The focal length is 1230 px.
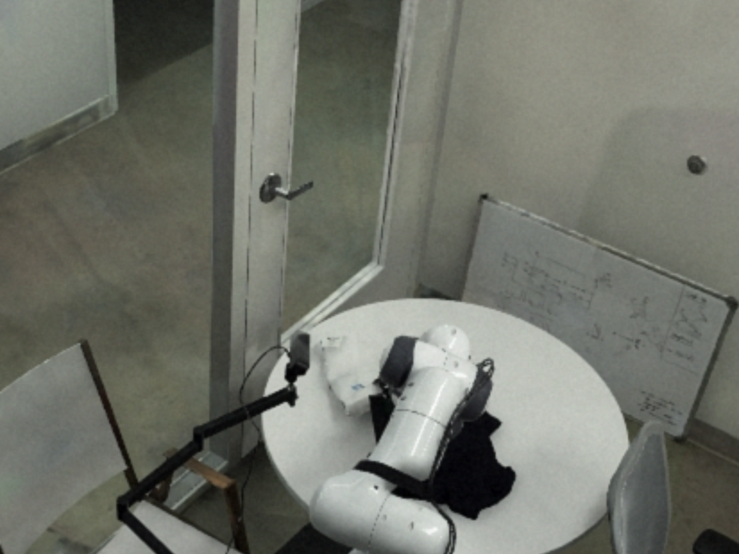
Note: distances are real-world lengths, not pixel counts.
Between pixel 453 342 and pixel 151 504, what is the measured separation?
1117mm

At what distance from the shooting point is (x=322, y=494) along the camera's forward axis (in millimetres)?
2086

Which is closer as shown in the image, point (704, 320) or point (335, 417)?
point (335, 417)

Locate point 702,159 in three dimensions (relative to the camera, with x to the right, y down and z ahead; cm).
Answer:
(95.0, -33.5, 351.6)

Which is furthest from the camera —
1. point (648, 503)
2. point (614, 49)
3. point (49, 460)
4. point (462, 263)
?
point (462, 263)

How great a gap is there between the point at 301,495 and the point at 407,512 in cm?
74.3

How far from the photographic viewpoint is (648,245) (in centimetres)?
377.4

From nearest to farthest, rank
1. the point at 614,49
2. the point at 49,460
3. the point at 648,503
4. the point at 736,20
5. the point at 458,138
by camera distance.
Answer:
1. the point at 648,503
2. the point at 49,460
3. the point at 736,20
4. the point at 614,49
5. the point at 458,138

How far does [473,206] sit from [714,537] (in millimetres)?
1507

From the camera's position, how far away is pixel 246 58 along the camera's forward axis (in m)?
2.89

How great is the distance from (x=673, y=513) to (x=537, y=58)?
1456 millimetres

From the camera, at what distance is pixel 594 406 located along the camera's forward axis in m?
3.08

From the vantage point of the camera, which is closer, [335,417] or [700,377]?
[335,417]

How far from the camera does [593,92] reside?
3.63 meters

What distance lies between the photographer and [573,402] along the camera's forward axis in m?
3.08

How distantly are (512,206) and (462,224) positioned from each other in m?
0.25

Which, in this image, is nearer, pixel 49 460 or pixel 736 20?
pixel 49 460

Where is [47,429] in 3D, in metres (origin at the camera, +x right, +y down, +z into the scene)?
(-0.758, 0.360, 2.872)

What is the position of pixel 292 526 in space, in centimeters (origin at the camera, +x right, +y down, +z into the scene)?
(-22.7, 73.5, 360.2)

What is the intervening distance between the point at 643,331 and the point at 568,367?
813mm

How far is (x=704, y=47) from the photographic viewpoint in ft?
11.01

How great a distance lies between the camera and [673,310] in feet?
12.51

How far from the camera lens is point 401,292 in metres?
4.29
